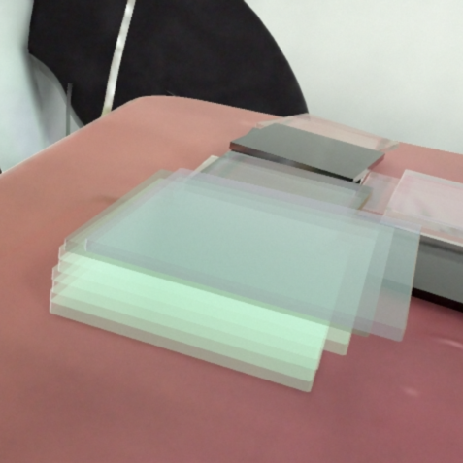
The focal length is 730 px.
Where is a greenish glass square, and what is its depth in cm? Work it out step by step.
Pixel: (115, 271)
Edge pixels: (59, 251), (348, 340)
Apparent size = sqrt((348 - 59)^2 + (340 - 251)^2) = 302 px
Real size ≈ 7.0 cm
Depth = focal length * real size / apparent size = 730 * 7.0 / 302 = 16.9 cm
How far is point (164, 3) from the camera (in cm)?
139.9
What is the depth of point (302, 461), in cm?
14.4
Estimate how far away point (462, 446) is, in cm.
15.8
